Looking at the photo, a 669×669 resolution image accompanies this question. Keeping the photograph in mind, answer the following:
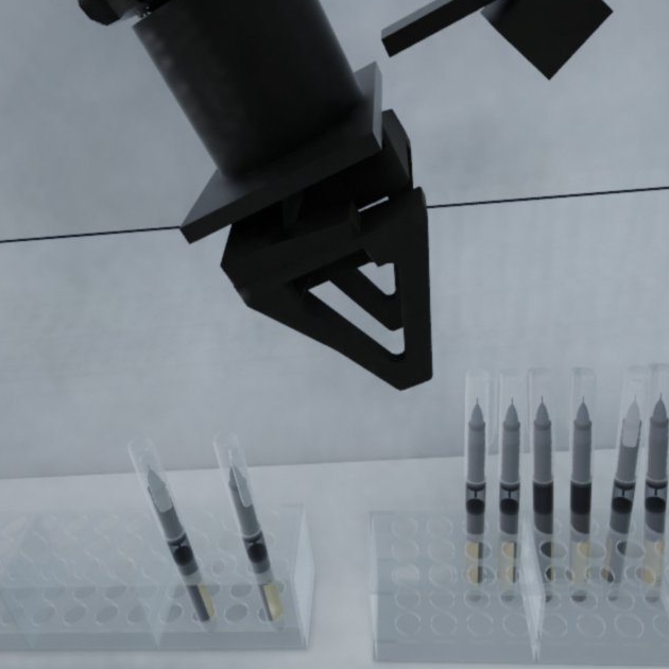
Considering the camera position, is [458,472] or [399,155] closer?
[399,155]

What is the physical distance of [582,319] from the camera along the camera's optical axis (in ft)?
1.327

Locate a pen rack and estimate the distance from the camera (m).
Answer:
(61,619), 0.359 m

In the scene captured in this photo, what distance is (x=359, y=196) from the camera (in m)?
0.225

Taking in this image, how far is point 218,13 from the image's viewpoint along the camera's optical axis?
19.7cm

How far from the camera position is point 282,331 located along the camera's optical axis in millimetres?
415

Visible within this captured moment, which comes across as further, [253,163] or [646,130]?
[646,130]

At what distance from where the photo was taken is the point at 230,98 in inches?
8.23

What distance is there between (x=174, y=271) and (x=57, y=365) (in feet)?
0.355

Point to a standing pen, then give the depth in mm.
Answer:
[477, 440], 314 mm

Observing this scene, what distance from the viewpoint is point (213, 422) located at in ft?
1.496

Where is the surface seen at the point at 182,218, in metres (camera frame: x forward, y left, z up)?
(0.375, 0.083, 0.064)

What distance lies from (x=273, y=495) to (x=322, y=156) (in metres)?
0.302

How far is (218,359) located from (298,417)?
68 millimetres

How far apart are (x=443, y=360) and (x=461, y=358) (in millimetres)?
11

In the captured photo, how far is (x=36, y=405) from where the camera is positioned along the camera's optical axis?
1.481 ft

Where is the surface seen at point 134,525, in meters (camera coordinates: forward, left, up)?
(0.439, 0.129, -0.123)

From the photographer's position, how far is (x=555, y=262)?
0.384 metres

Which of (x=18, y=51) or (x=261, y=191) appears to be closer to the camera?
(x=261, y=191)
